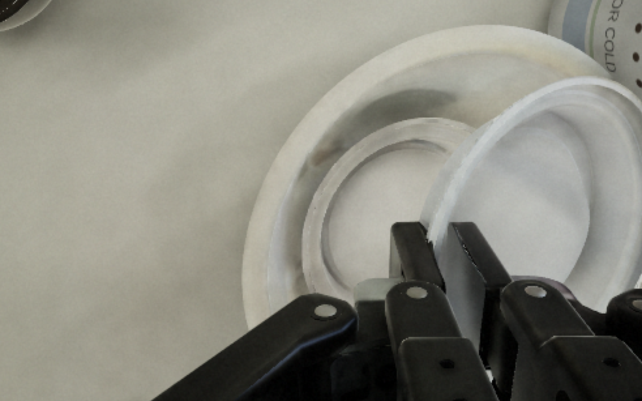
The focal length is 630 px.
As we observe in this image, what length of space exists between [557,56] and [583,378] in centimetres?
13.7

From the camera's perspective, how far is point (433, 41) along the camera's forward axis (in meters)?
0.187

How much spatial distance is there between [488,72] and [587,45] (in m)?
0.042

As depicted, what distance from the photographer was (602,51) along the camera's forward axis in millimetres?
225

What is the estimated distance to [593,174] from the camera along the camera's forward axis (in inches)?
7.90

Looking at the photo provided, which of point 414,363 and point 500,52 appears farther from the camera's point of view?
point 500,52

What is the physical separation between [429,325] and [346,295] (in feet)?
0.491

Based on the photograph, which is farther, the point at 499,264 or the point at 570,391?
the point at 499,264

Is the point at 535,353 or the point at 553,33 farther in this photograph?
the point at 553,33

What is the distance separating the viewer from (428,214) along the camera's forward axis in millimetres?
166

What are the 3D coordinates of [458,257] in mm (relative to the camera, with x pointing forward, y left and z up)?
(153, -33, -14)

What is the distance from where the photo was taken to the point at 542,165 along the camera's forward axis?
186 millimetres

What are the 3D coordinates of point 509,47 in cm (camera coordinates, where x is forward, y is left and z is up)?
(19.5, -5.8, 4.7)

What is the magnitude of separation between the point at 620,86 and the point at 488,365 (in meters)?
0.086

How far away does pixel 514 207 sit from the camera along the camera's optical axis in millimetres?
182

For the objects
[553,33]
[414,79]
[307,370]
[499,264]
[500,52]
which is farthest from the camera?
[553,33]

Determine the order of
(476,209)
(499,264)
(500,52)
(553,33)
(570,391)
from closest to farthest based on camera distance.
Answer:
(570,391) → (499,264) → (476,209) → (500,52) → (553,33)

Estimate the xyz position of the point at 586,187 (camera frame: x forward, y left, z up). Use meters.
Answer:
(0.202, -0.085, 0.004)

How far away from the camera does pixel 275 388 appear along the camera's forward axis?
0.101 metres

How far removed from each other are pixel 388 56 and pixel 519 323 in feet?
0.320

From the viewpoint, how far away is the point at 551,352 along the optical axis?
0.099m

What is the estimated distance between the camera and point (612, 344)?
9.8cm

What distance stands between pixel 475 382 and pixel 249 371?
0.034 metres
